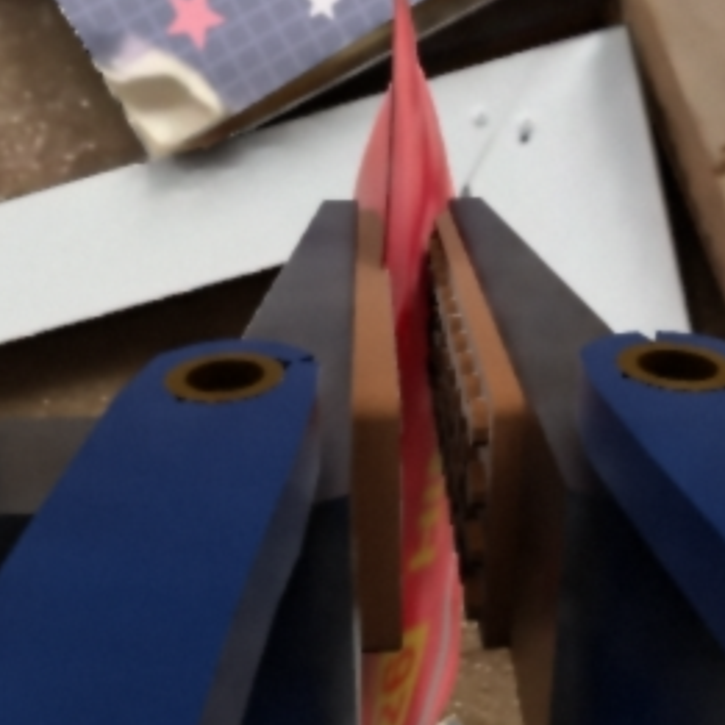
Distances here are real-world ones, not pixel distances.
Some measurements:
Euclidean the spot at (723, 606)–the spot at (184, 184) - 0.269 m
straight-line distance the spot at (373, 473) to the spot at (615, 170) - 0.250 m
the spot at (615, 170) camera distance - 0.277 m
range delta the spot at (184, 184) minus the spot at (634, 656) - 0.236 m
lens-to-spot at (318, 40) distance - 0.257 m
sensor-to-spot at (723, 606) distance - 0.029 m
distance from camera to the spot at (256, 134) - 0.274 m
